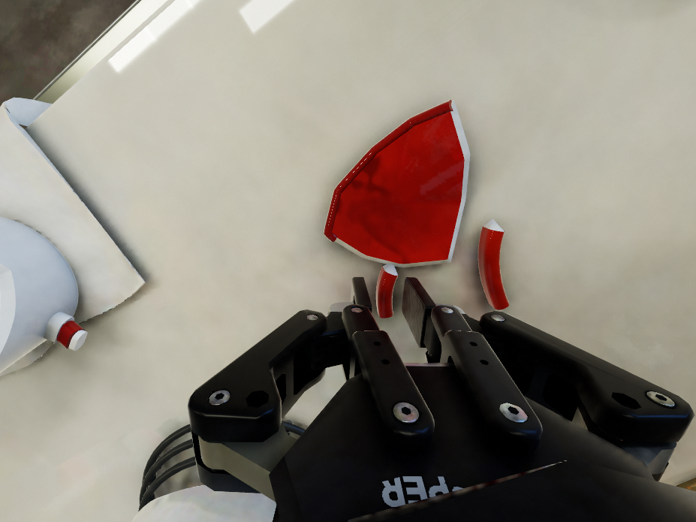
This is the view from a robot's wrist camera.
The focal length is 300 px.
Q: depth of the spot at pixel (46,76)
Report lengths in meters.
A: 0.872
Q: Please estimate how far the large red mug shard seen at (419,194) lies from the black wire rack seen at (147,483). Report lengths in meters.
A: 0.274
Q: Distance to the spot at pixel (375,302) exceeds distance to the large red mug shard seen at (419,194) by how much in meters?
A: 0.028
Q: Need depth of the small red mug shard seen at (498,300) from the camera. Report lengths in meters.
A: 0.183
